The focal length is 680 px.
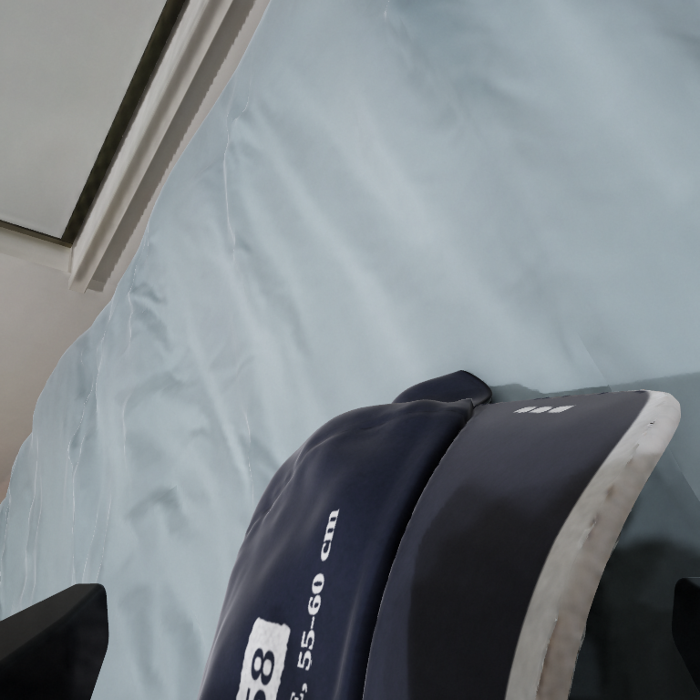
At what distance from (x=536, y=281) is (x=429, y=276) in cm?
7.3

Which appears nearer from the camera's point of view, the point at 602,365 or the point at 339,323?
the point at 602,365

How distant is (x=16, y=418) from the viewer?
5.260ft

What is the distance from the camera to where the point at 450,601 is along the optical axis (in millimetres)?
108

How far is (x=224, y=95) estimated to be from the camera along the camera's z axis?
0.595 meters

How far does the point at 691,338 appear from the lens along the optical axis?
0.598 ft

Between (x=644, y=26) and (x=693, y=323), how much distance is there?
10.3 cm

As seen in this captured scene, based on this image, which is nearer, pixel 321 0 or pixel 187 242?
pixel 321 0

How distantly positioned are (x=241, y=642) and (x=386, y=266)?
0.201 metres

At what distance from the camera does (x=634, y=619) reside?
180 millimetres

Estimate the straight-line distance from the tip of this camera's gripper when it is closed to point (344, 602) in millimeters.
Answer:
48

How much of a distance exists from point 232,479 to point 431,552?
31.0 cm

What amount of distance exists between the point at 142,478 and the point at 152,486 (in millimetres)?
12

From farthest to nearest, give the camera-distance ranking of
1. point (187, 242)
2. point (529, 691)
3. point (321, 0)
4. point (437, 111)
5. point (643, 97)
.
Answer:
point (187, 242), point (321, 0), point (437, 111), point (643, 97), point (529, 691)

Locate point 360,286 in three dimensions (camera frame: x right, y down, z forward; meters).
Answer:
(0.005, -0.032, 0.346)

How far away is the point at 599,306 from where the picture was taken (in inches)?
7.85

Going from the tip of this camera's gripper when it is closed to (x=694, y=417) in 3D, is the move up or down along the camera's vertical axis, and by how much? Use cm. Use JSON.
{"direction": "up", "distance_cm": 2.3}

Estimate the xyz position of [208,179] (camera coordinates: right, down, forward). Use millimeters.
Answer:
(-120, -145, 572)

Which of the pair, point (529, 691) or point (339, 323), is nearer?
point (529, 691)

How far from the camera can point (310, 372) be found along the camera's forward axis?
365 mm

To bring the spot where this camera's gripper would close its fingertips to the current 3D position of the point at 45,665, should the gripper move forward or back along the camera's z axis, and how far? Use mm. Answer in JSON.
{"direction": "back", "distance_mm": 22}

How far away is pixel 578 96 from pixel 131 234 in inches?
44.82

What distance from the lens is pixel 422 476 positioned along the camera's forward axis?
0.538 feet

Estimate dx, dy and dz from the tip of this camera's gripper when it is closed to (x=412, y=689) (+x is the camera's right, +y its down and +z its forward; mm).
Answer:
(4, 14, 5)

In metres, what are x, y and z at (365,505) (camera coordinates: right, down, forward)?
(0.004, 0.037, 0.162)

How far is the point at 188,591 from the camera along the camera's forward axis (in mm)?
455

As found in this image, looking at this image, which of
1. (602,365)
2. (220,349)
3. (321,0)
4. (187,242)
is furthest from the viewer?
(187,242)
